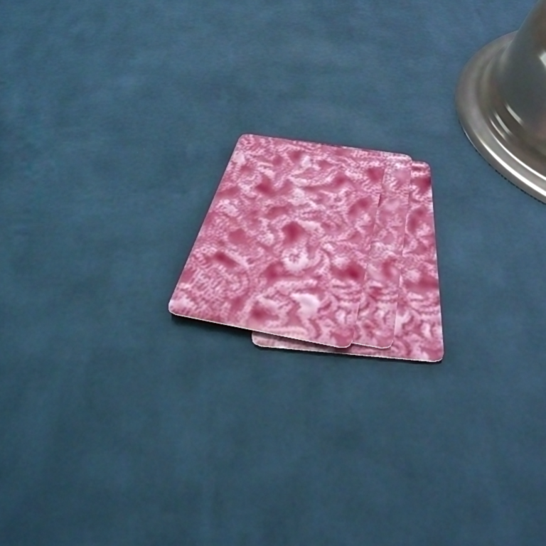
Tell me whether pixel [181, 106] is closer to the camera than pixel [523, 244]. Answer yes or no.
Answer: no
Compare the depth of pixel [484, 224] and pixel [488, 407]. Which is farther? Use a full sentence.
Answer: Of pixel [484, 224] and pixel [488, 407], the one farther from the camera is pixel [484, 224].
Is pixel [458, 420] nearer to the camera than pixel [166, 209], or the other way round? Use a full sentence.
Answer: Comparing pixel [166, 209] with pixel [458, 420], the nearer to the camera is pixel [458, 420].
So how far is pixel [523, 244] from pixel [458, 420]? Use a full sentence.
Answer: The distance separating pixel [523, 244] and pixel [458, 420] is roughly 7.2 cm.
